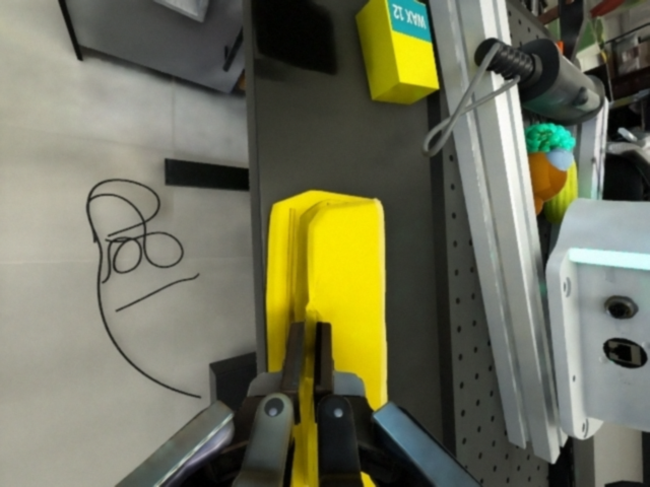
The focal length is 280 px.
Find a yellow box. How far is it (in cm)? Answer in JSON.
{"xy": [380, 22], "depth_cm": 18.8}
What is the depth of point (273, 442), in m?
0.083
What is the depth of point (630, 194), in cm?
40.0
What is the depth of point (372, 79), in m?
0.206
